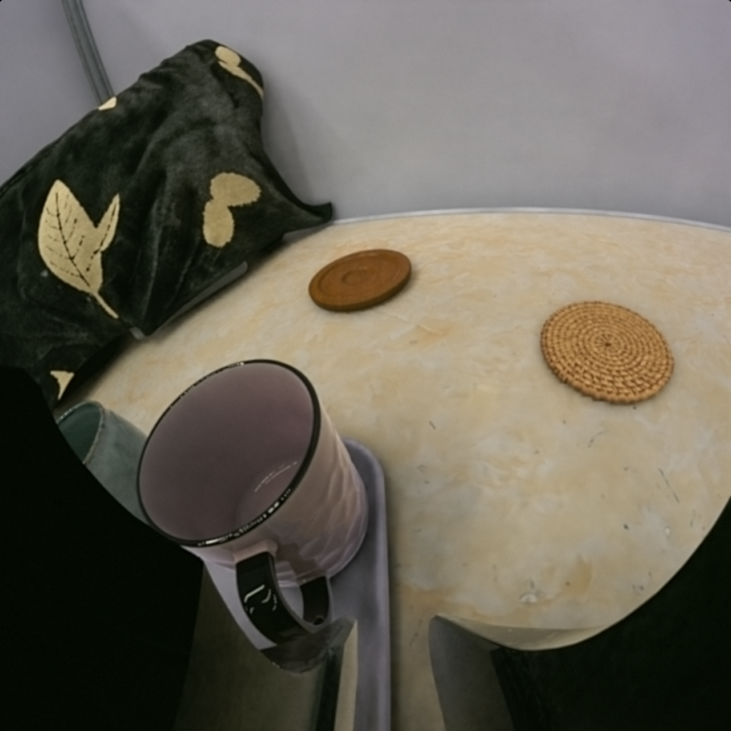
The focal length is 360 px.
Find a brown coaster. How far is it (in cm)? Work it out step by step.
Location: (344, 284)
Endpoints: (310, 297), (411, 264)
Span in the image = √((411 - 310)² + (297 - 264)²) = 106 px
Physical span ≈ 10.7 cm
Distance = focal length × physical span / span in the image = 360 × 10.7 / 106 = 36.3 cm
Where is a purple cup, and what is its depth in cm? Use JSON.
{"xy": [287, 474], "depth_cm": 20.7}
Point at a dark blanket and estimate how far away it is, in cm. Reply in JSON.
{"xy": [77, 270], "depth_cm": 30.0}
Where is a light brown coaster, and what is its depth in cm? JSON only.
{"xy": [639, 363], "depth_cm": 19.7}
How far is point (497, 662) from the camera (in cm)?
3.9
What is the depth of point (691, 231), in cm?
30.2
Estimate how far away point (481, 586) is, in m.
0.142
